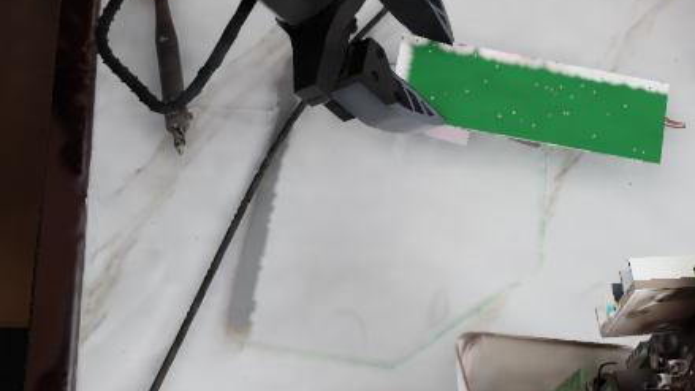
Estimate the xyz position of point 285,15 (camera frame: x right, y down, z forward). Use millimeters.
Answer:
(-33, -96, 615)

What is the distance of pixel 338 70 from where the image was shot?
61.0 centimetres

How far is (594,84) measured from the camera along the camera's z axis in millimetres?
703

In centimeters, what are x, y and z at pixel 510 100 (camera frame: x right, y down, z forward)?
(9.8, -5.7, 69.2)

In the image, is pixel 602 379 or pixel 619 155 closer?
pixel 602 379

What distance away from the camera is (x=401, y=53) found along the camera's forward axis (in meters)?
0.70

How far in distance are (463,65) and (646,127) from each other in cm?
11.6

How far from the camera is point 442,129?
2.244 feet

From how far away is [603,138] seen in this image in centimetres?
68.2

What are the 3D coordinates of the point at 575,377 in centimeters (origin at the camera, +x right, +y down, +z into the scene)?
(11.1, 8.9, 56.2)

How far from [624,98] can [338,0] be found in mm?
200

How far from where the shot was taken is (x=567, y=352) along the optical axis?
585mm

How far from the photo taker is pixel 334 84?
60.8 centimetres

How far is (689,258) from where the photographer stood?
501 millimetres

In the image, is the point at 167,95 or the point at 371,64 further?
the point at 167,95

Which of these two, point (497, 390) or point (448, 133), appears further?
point (448, 133)

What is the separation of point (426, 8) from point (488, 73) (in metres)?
0.05

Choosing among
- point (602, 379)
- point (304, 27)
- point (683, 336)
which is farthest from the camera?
point (304, 27)

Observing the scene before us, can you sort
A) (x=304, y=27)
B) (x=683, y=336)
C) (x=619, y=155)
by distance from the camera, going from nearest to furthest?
(x=683, y=336) < (x=304, y=27) < (x=619, y=155)

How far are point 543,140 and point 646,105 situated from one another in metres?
0.07

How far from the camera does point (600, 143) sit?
68.0 centimetres

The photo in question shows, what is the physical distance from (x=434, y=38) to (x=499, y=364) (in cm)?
21.6

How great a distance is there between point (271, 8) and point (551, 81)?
0.19 m
